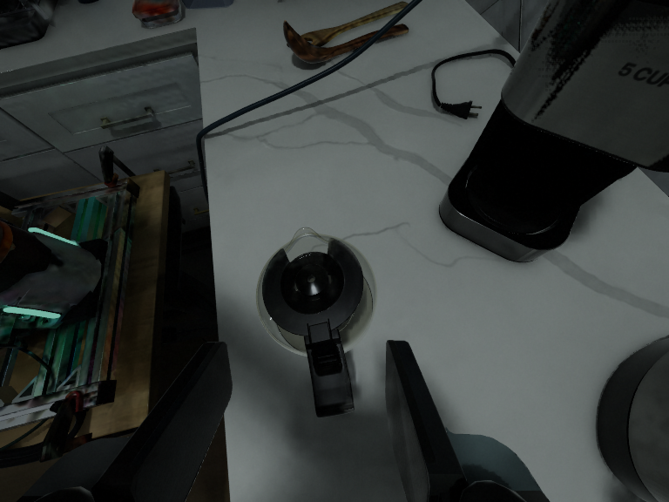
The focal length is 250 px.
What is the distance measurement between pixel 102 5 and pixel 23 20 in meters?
0.191

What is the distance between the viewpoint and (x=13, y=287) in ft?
1.329

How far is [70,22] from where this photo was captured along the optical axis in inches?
26.84

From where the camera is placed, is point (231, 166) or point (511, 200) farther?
point (231, 166)

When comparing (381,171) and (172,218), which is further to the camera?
(172,218)

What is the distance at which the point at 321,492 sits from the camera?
24.5 cm

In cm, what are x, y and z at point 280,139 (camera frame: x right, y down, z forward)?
(-9.6, -19.7, 44.5)

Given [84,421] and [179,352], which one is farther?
[179,352]

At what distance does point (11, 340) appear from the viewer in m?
0.509

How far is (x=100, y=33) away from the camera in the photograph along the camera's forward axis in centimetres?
64.5

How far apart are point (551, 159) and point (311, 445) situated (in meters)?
0.436

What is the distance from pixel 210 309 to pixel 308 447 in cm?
65.9

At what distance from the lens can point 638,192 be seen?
0.354 meters

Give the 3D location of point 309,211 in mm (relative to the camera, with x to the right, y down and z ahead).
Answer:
(-37, -60, 379)

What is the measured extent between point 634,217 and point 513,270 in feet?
0.625

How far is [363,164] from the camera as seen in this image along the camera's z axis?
16.11 inches

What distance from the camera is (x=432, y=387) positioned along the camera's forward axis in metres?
0.275
